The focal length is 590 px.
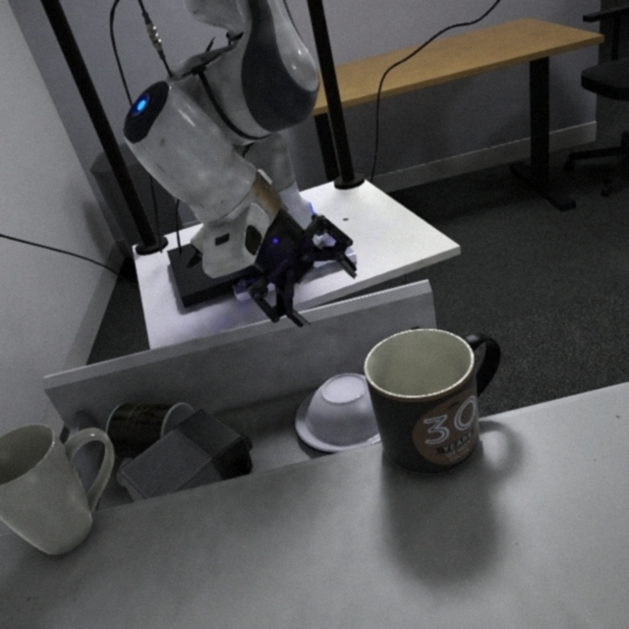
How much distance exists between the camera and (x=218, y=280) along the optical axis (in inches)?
44.66

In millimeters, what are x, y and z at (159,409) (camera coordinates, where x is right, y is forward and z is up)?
(-220, 833, -135)

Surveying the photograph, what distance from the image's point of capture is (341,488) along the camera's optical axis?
0.508 metres

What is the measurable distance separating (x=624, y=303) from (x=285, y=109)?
71.92 inches

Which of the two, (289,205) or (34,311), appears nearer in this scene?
(289,205)

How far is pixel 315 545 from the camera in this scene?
467 millimetres

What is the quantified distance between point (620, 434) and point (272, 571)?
0.308 metres

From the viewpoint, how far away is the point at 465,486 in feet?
1.586

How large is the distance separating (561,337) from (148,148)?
1722mm

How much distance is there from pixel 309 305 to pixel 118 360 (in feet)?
1.165

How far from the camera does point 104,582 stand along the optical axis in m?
0.481

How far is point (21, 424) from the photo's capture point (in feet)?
6.215

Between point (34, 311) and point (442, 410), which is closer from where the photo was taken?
point (442, 410)

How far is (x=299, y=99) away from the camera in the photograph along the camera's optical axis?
0.609 meters

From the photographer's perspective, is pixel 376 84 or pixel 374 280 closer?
pixel 374 280

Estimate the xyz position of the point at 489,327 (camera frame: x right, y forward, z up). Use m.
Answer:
(0.626, 2.096, -0.047)

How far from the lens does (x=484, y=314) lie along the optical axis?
216.5 centimetres

